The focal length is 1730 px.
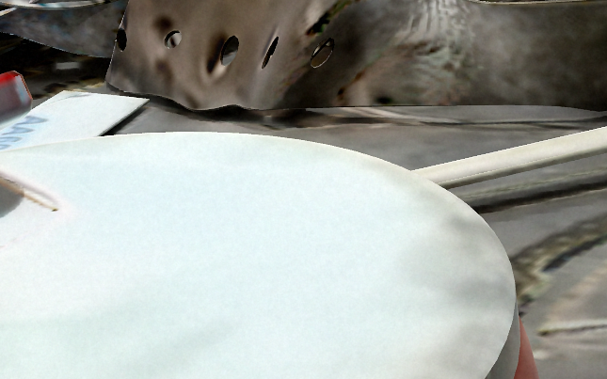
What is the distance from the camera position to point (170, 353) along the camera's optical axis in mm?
289

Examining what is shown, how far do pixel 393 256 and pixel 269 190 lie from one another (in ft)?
0.145

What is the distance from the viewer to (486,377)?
273 millimetres

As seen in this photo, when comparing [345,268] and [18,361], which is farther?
[345,268]

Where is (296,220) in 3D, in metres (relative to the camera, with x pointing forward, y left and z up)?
(0.337, 0.001, -0.006)

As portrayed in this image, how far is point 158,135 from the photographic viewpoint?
38.2 centimetres

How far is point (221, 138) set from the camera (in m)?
0.377

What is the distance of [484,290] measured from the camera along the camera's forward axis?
297mm

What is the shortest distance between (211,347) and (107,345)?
0.018 meters

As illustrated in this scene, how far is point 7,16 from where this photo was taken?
0.590m

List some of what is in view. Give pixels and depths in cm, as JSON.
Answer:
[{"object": "long pale strip", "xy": [466, 171], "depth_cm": 47.8}, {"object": "curled perforated strip", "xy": [433, 28], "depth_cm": 54.1}]

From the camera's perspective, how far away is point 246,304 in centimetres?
30.4

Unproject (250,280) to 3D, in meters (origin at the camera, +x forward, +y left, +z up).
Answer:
(0.313, 0.010, -0.017)

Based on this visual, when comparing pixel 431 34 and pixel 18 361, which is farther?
pixel 431 34

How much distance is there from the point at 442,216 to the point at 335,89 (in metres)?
0.230

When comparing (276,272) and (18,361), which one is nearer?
(18,361)

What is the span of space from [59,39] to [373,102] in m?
0.122

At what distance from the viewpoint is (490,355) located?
0.913ft
